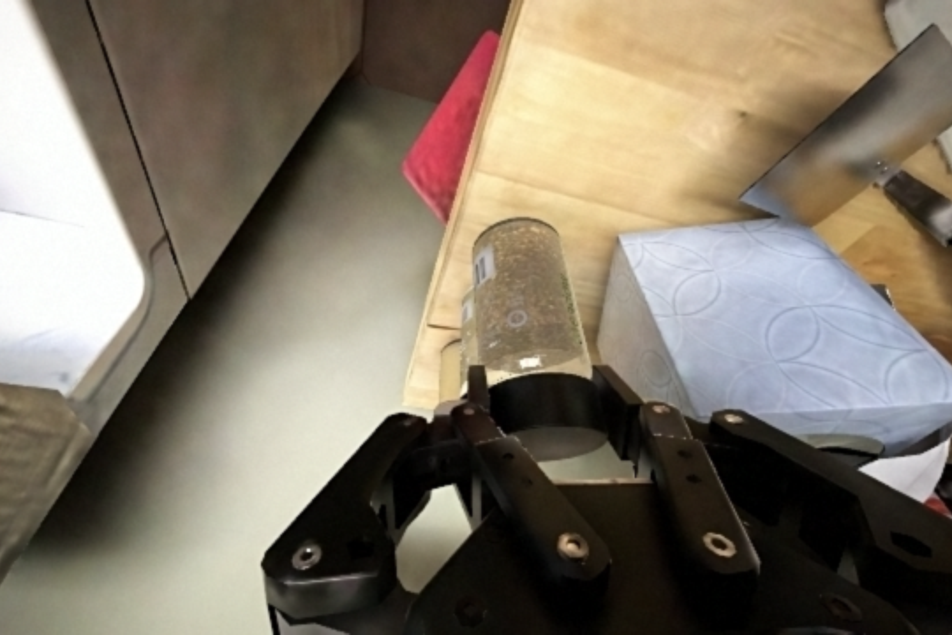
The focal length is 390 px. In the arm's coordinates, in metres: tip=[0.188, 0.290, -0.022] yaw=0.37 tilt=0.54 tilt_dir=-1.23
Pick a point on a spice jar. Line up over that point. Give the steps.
Spice jar: at (529, 268)
Going straight down, the gripper lands at: (530, 350)
Offset right in the image ≈ -0.002 m
Offset up in the image ≈ 0.031 m
Image right, in the arm's axes = (cos(yaw), sin(yaw)) = (cos(0.37), sin(0.37)) = (0.932, 0.362)
Image up, in the arm's axes = (-sin(yaw), cos(yaw)) = (-0.362, 0.932)
Move = offset right × image right + offset up × image up = -0.002 × (0.932, 0.362) + 0.031 × (-0.362, 0.932) = (-0.013, 0.028) m
Target = tip + move = (0.188, 0.290) + (-0.013, 0.028) = (0.175, 0.318) m
Distance to move = √((-0.013)² + 0.028²) = 0.031 m
Lined up before the move (within 0.02 m)? 0.031 ≥ 0.02, so no
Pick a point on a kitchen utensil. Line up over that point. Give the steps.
Kitchen utensil: at (910, 106)
Going straight down, the gripper lands at: (530, 350)
Offset right in the image ≈ 0.159 m
Offset up in the image ≈ 0.080 m
Image right, in the arm's axes = (cos(yaw), sin(yaw)) = (cos(0.37), sin(0.37)) = (0.932, 0.362)
Image up, in the arm's axes = (-sin(yaw), cos(yaw)) = (-0.362, 0.932)
Move = offset right × image right + offset up × image up = 0.159 × (0.932, 0.362) + 0.080 × (-0.362, 0.932) = (0.119, 0.132) m
Target = tip + move = (0.188, 0.290) + (0.119, 0.132) = (0.307, 0.422) m
Distance to move = √(0.119² + 0.132²) = 0.178 m
Lined up before the move (within 0.02 m)? 0.178 ≥ 0.02, so no
